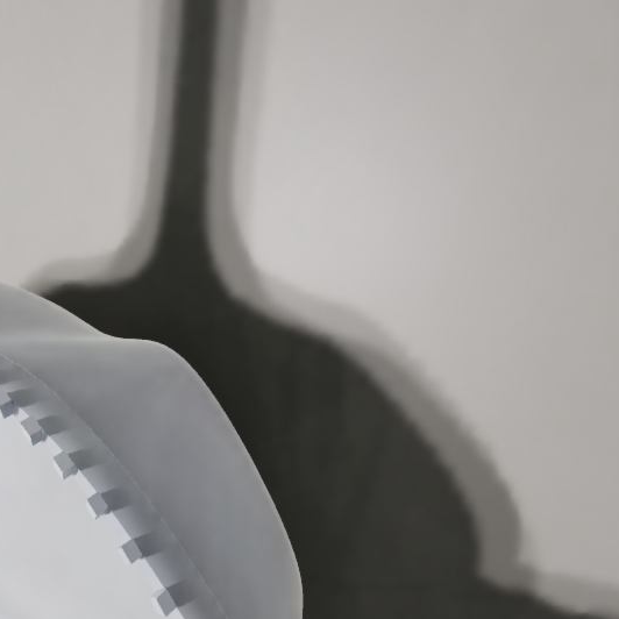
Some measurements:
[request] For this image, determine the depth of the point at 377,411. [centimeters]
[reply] 12.5 centimeters
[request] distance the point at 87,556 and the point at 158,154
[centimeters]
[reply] 15.2 centimeters
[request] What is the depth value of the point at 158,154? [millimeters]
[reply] 142 millimeters
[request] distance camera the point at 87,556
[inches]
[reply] 5.2 inches
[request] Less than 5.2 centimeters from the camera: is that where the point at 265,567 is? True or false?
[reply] false
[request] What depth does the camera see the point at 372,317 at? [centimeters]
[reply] 12.2 centimeters
